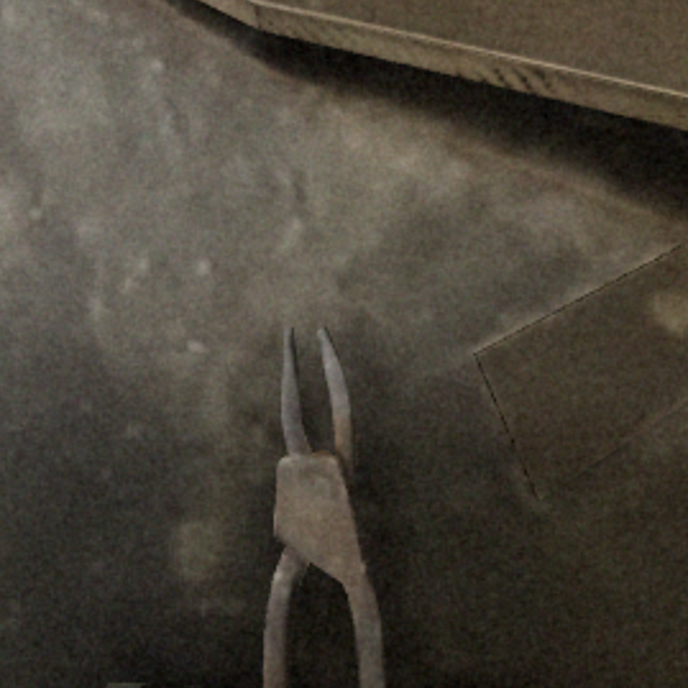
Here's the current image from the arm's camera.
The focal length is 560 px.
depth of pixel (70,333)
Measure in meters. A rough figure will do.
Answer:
It's about 0.09 meters away.
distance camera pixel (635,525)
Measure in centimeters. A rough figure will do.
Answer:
About 9 centimeters.
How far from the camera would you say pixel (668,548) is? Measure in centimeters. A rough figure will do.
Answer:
Maybe 9 centimeters.
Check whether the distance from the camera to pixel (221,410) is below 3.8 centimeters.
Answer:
No
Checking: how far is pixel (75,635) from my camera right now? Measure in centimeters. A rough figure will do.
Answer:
Around 8 centimeters.
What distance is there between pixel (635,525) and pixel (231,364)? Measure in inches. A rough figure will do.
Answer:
3 inches or so.
